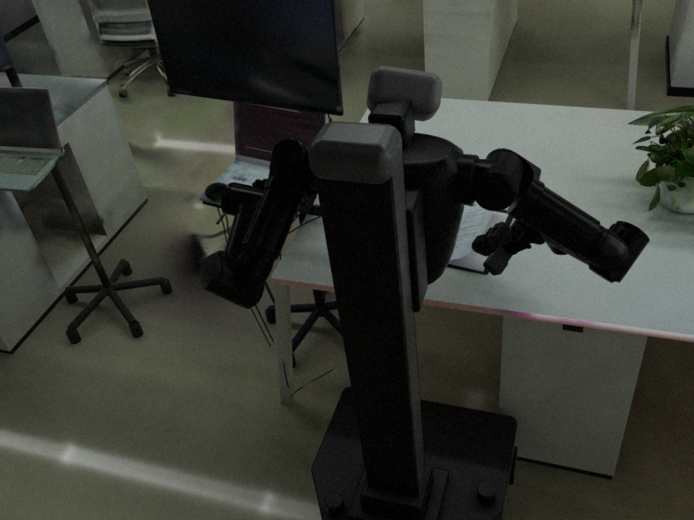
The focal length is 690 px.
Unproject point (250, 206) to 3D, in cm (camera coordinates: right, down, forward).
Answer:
(-23.0, -12.7, 164.8)

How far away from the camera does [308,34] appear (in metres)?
1.908

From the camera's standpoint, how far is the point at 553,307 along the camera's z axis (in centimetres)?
191.6

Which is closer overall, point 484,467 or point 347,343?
point 347,343

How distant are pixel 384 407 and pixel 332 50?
38.32 inches

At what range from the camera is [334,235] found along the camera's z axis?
1.346 metres

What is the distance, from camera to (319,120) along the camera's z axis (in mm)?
2209

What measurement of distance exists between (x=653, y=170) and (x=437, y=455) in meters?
1.070

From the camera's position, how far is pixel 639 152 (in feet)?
8.020

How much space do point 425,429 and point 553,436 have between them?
432mm

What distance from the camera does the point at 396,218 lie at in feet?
4.215

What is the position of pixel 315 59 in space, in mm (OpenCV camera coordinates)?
(-88, -564, 1950)

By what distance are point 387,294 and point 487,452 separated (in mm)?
923

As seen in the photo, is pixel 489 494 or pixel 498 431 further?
pixel 498 431

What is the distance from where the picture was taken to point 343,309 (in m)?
1.478

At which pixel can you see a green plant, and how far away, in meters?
[674,197], 2.152 meters

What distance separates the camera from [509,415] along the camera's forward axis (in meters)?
2.252
